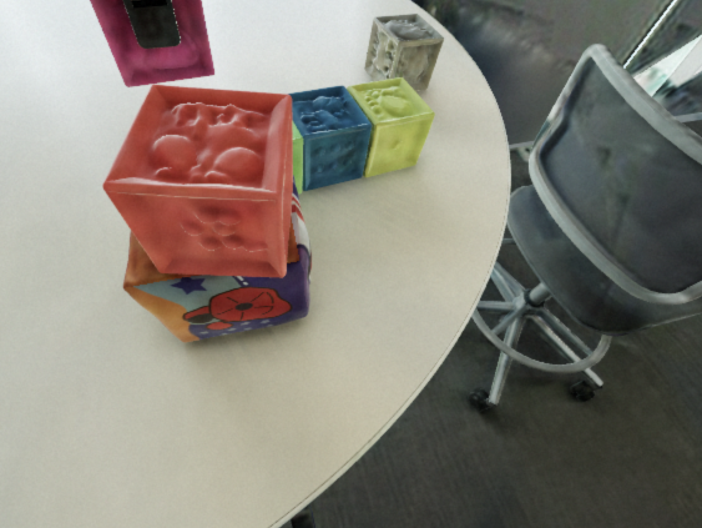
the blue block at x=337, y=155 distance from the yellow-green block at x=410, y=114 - 0.068 m.
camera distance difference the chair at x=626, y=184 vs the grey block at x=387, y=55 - 0.258 m.
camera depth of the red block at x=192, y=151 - 0.117 m.
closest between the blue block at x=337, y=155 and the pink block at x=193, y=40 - The pink block.
